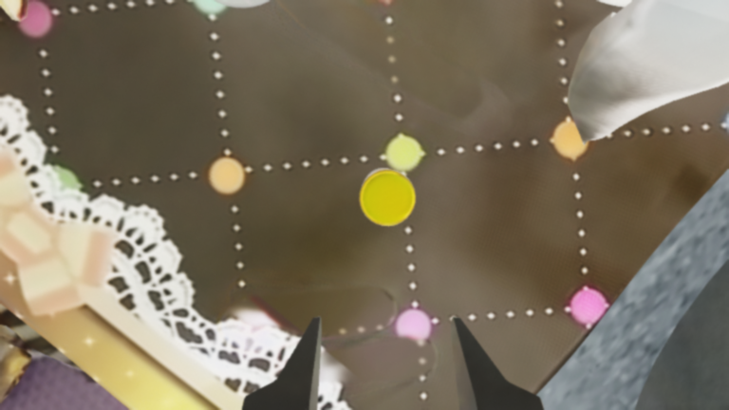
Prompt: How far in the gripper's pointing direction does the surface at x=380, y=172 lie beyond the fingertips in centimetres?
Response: 4.6

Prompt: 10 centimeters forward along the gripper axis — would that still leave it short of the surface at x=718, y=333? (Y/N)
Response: Y

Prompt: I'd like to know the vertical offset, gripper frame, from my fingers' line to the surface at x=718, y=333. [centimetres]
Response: down: 16.7

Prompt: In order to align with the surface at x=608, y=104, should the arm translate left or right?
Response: right

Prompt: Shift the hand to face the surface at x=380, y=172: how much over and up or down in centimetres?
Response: left: 0.1, then up: 1.9

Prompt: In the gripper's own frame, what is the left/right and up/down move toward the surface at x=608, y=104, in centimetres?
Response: right: 6.2, then up: 4.1

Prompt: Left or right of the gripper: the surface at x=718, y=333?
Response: right

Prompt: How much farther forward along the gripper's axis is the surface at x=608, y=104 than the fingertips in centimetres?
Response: 4.4

